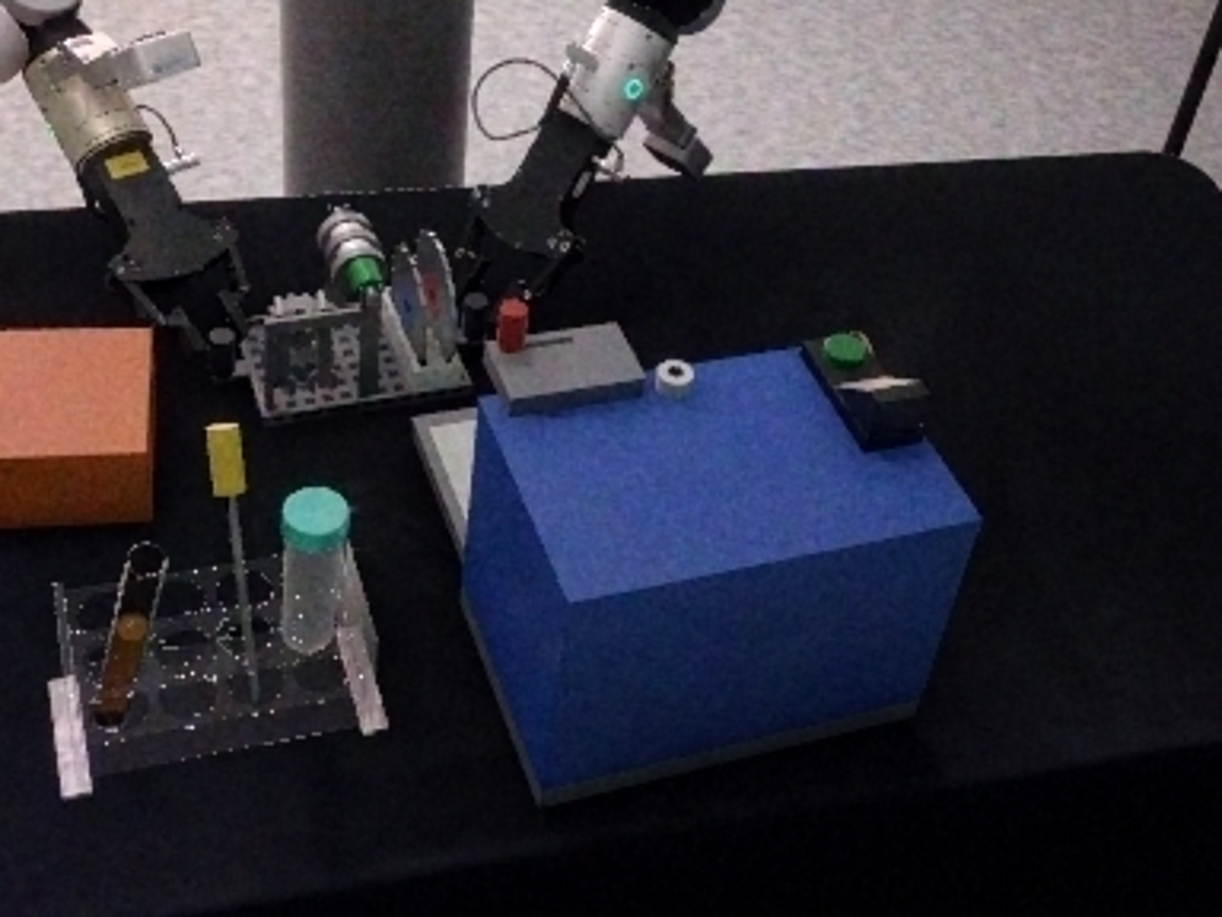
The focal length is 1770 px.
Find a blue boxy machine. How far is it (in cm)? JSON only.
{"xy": [641, 523], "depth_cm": 89.3}
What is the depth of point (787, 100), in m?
2.971
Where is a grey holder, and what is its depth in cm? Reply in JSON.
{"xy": [373, 383], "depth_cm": 116.2}
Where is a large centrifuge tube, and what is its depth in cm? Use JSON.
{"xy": [319, 577], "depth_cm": 93.6}
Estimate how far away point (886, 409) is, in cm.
94.2
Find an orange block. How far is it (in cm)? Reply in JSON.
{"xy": [55, 425], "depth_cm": 104.2}
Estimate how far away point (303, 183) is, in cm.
161.1
